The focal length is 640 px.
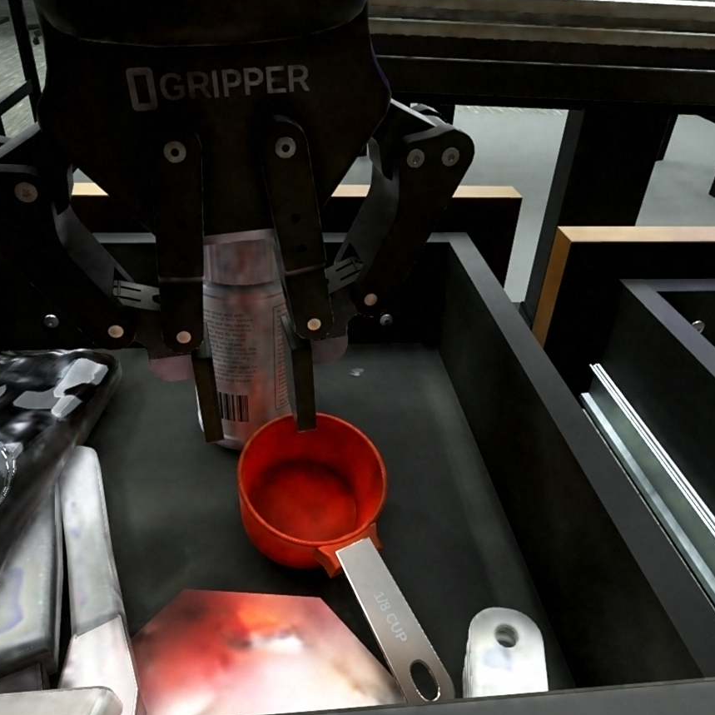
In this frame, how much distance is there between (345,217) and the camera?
1.179 feet

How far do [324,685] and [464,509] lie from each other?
10.1 centimetres

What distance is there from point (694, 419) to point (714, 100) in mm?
291

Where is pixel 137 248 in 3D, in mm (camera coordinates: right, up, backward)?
(-116, 58, -341)

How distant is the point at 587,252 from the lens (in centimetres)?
32.2

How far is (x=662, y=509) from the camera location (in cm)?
29.1

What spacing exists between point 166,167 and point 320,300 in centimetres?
5.9

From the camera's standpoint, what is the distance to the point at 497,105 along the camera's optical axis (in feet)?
1.822

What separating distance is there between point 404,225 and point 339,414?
0.537ft

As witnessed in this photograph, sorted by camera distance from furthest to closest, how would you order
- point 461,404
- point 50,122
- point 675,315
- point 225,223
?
1. point 461,404
2. point 675,315
3. point 225,223
4. point 50,122

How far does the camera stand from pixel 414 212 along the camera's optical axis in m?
0.183

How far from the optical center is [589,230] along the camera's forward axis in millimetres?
330

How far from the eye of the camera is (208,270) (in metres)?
0.250

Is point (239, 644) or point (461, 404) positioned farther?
point (461, 404)

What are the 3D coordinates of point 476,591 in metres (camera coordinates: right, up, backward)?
(0.046, -0.090, -0.245)

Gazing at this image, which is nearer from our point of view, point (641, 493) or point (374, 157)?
point (374, 157)

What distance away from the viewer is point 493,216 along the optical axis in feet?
1.215

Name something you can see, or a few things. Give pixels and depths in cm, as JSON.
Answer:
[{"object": "small red measuring cup", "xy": [300, 487], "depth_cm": 26.7}]
